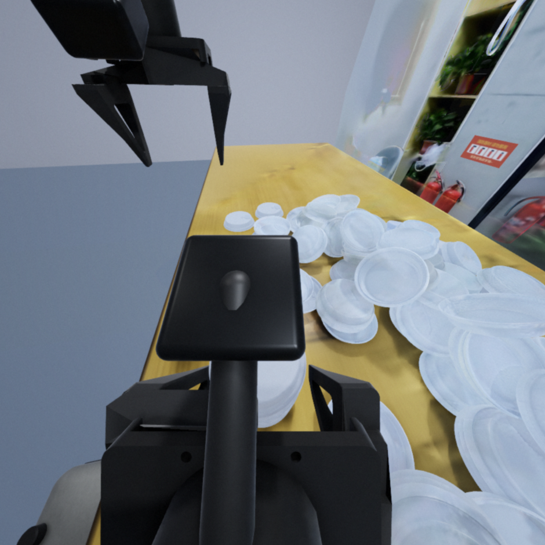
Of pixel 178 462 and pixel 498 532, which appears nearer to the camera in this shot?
pixel 178 462

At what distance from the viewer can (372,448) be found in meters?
0.067

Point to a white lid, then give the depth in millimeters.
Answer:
[330, 300], 257 millimeters

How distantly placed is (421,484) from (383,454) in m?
0.099

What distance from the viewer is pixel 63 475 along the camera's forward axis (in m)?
0.548

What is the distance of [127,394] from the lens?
0.092 meters

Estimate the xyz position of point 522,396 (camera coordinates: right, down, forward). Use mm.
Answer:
(226, 112, 163)

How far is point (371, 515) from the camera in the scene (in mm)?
67

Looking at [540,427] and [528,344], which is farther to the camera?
[528,344]

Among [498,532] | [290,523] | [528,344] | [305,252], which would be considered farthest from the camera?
[305,252]

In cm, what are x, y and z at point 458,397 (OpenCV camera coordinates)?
(21.0, 14.0, 20.4)

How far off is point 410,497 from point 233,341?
20.1 cm

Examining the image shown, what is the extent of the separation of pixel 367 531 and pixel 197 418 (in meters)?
0.075

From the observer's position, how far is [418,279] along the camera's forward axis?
0.224m

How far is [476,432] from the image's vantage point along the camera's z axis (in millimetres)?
168

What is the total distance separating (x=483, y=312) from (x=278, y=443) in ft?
0.934

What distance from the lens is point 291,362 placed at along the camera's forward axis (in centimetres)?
14.2

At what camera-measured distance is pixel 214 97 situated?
6.50 inches
